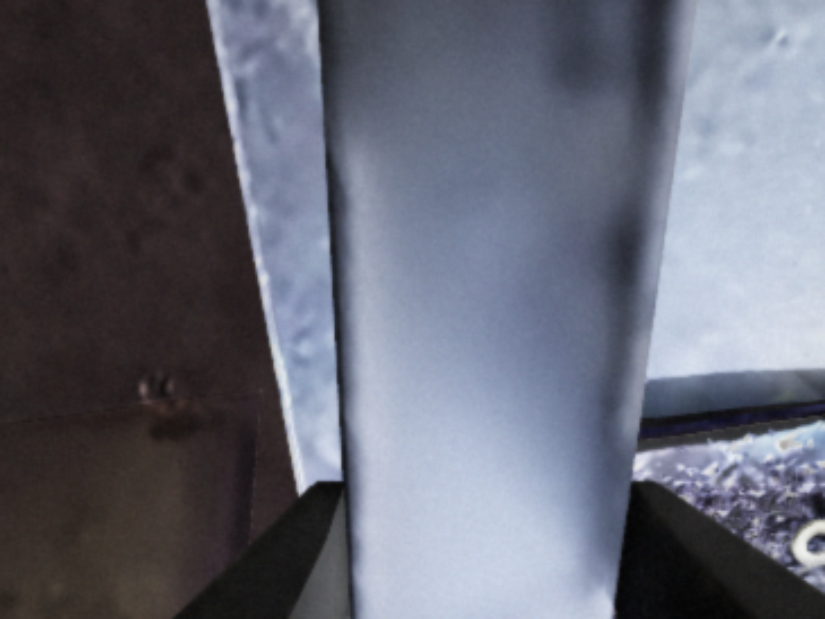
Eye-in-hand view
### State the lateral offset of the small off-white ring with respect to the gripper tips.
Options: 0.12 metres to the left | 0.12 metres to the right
0.12 metres to the right

